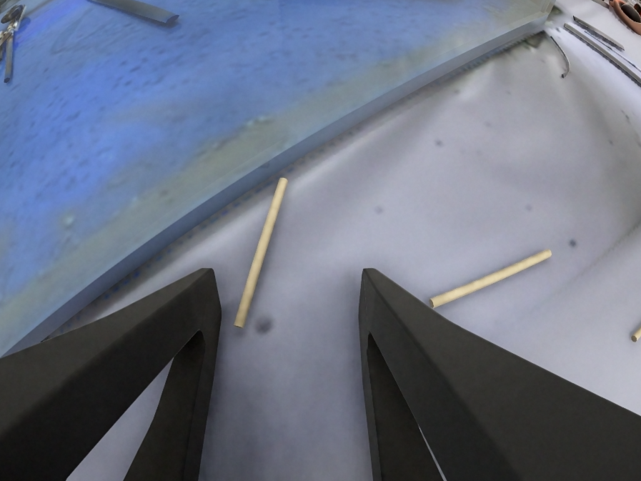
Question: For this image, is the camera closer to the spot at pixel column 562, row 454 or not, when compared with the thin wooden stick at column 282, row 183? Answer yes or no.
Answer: yes

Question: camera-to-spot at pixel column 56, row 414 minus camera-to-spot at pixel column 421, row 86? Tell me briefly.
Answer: Estimated -9.0 cm.

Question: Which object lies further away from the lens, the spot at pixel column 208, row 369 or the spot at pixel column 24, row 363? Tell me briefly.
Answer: That would be the spot at pixel column 208, row 369.

